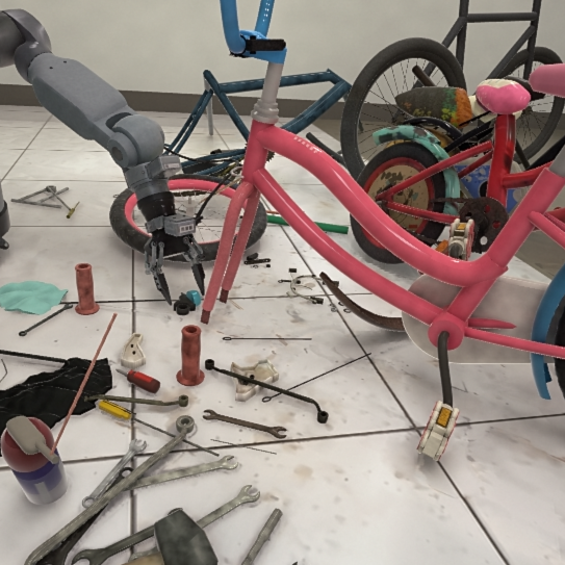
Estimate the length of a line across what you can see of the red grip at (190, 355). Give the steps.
Real size ≈ 9.3 cm
Opposite edges: (190, 324), (190, 386)
Apparent size = 386 − 324 = 62 px
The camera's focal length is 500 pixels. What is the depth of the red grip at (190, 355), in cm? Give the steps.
Depth = focal length × real size / apparent size = 500 × 9.3 / 62 = 75.0 cm
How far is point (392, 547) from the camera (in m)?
0.54
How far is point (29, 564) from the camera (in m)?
0.48
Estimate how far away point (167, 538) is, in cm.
49.3
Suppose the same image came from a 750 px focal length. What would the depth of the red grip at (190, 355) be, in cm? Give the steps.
Depth = focal length × real size / apparent size = 750 × 9.3 / 62 = 112.5 cm
